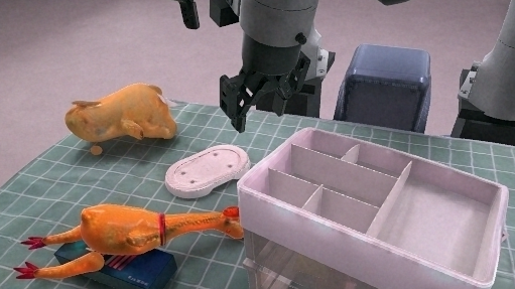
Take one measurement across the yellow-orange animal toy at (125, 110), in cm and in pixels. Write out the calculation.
True span ≈ 9.5 cm
Opposite edges: (124, 87), (126, 134)
Span in pixels = √((126 - 124)² + (134 - 87)²) = 47 px
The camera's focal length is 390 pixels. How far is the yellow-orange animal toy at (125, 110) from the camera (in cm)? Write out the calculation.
Distance from the camera = focal length · true span / span in pixels = 390 · 9.5 / 47 = 78.8 cm
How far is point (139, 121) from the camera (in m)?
0.740
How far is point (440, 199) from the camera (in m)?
0.395
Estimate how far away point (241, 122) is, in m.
0.565
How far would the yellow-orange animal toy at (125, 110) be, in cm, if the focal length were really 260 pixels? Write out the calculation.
Distance from the camera = focal length · true span / span in pixels = 260 · 9.5 / 47 = 52.6 cm
